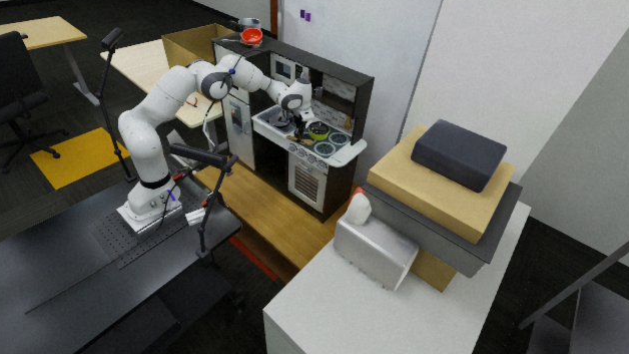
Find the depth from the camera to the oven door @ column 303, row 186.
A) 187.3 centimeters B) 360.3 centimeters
A) 187.3 centimeters

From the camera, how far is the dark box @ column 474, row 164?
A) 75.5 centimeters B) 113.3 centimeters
A) 75.5 centimeters

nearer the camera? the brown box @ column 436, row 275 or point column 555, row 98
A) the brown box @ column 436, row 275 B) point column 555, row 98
A) the brown box @ column 436, row 275

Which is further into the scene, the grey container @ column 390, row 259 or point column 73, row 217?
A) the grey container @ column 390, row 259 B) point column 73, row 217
B) point column 73, row 217

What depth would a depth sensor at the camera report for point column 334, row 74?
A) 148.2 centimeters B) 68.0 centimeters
A) 148.2 centimeters

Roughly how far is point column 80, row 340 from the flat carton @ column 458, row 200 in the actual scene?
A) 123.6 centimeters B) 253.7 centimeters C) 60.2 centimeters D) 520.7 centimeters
A) 123.6 centimeters

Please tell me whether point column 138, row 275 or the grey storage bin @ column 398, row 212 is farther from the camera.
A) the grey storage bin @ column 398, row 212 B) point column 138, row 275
B) point column 138, row 275

